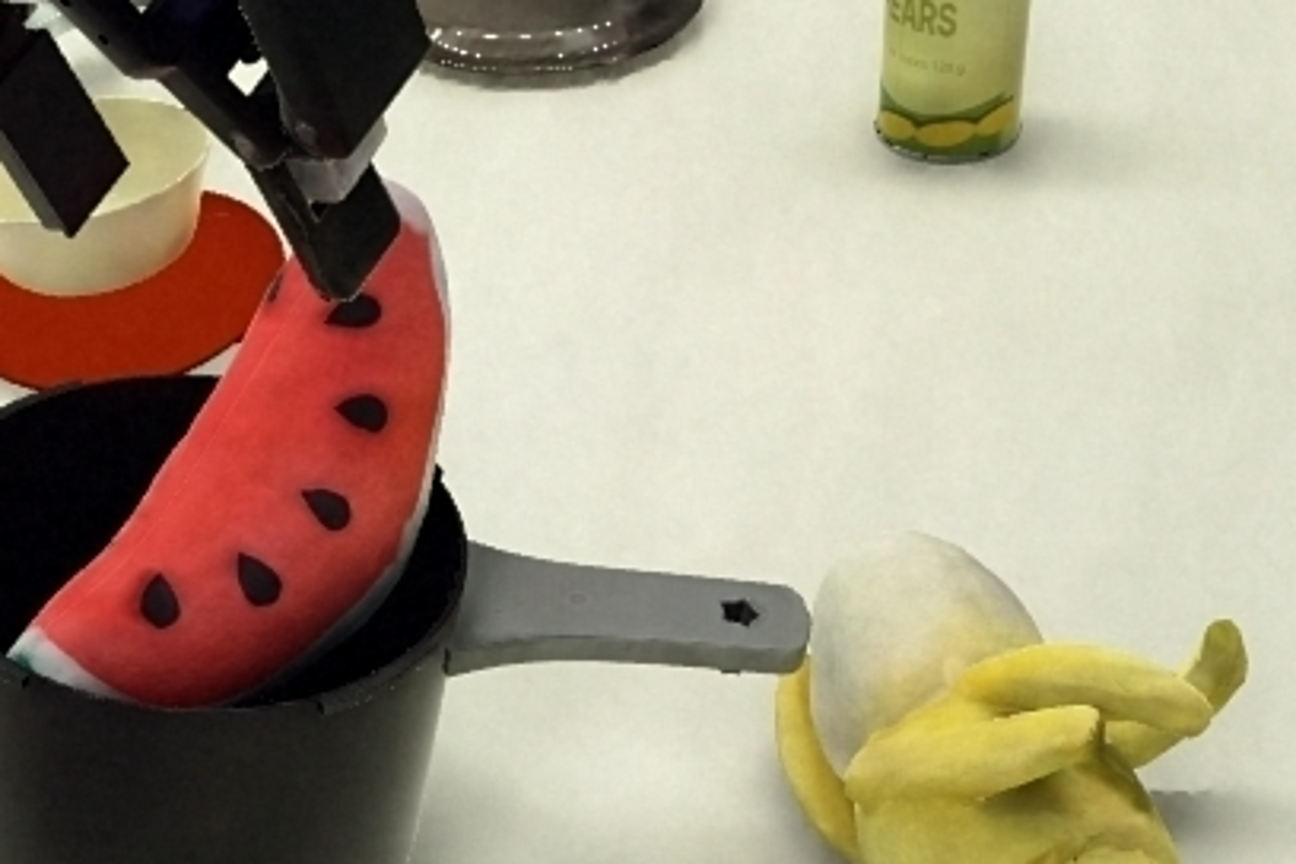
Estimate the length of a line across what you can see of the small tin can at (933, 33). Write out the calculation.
Actual size ≈ 4.2 cm
Edge pixels: (883, 30), (1028, 40)
Size in the image = sqrt((1028 - 883)^2 + (40 - 30)^2) = 145 px
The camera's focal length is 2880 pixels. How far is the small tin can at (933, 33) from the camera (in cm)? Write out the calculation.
Distance from the camera = focal length * actual size / size in the image = 2880 * 4.2 / 145 = 83.4 cm
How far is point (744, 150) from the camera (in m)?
0.875
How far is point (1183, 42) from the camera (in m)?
0.908
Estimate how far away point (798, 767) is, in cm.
63.4
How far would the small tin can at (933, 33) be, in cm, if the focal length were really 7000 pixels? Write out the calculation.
Distance from the camera = focal length * actual size / size in the image = 7000 * 4.2 / 145 = 202.8 cm
